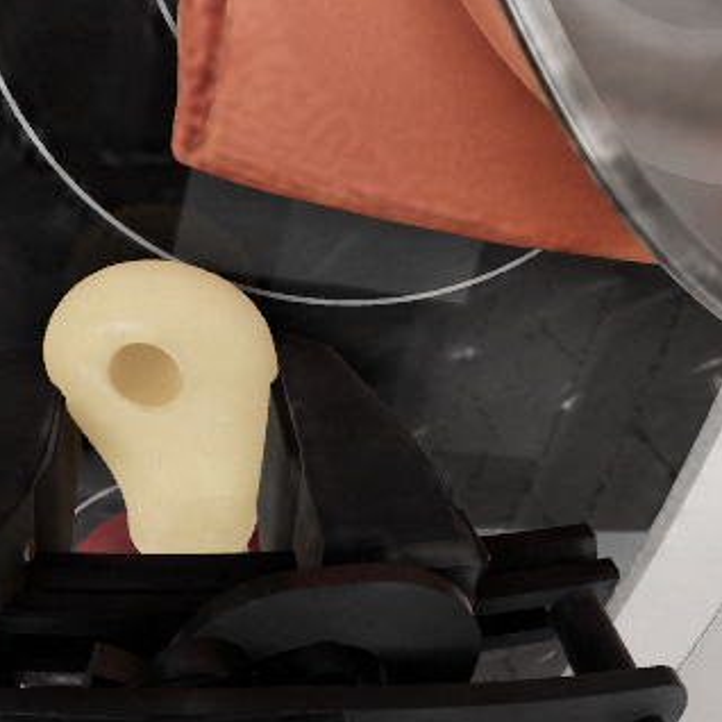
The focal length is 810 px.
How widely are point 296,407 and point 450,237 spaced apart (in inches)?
1.48

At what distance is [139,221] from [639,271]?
0.260 ft

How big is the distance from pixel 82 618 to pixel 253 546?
63 mm

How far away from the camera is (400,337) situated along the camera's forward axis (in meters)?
0.123

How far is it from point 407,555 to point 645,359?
7.8cm

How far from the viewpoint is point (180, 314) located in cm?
9.3

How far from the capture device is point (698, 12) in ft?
0.338

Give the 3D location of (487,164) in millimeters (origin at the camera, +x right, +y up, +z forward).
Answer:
(18, 26, 106)

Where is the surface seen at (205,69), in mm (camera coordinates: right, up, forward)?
(-19, 36, 94)

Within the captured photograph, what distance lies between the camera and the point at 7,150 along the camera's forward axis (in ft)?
0.317

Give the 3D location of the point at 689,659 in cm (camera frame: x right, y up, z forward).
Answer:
(8.8, -7.9, 19.4)

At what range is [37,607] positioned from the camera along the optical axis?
7.4 cm

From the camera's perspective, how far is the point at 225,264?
0.365 ft

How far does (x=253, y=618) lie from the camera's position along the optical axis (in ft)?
0.219

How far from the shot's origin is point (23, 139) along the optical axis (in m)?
0.096

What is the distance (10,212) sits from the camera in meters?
0.101

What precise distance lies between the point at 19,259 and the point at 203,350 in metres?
0.032
